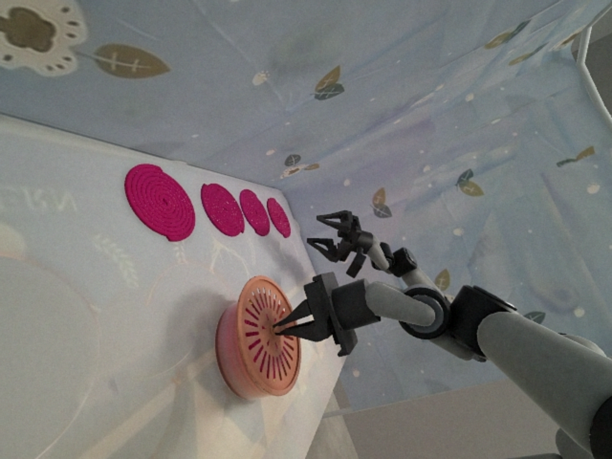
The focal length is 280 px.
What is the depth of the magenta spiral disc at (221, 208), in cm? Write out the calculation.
True size ≈ 11.8 cm
Edges: (207, 184), (237, 235)
Size in pixels = √((237 - 207)² + (235 - 184)²) = 59 px
Distance from the camera = focal length · true size / size in pixels = 280 · 11.8 / 59 = 56.0 cm
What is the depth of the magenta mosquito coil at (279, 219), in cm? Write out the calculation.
True size ≈ 12.9 cm
Edges: (268, 197), (288, 237)
Size in pixels = √((288 - 268)² + (237 - 197)²) = 45 px
Distance from the camera = focal length · true size / size in pixels = 280 · 12.9 / 45 = 80.3 cm
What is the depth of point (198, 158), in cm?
52.5
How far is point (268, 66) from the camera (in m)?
0.364
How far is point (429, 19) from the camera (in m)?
0.401
